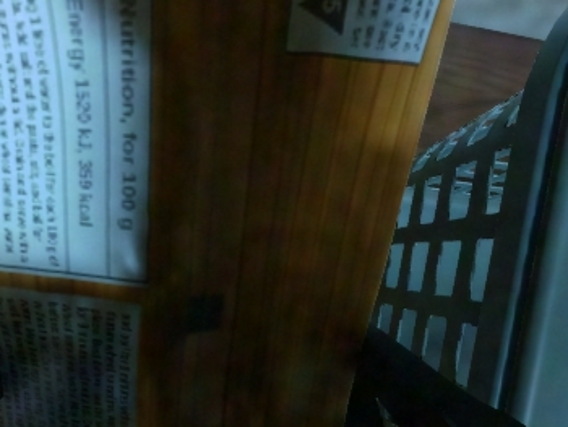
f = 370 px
Give the depth of the spot at pixel (563, 153) relative to the camera. Measure in mm.
=> 133
Is the separation between the dark grey plastic basket located at (559, 309) and the camera under 50 millimeters? (yes/no)
=> No
Estimate how far from the lens the spaghetti pack located at (253, 150) is. Measure in mm.
=> 61
i need the depth for the spot at pixel (458, 30)
Measure in mm.
=> 477
Need depth of the spot at pixel (365, 187) from the camera. Measure in mm.
=> 73
Work out which of the spot at pixel (468, 39) and the spot at pixel (521, 216) is closer to the camera.
=> spot at pixel (521, 216)
Who is nearer to the camera, the spot at pixel (567, 307) or the spot at pixel (461, 263)?
=> spot at pixel (567, 307)
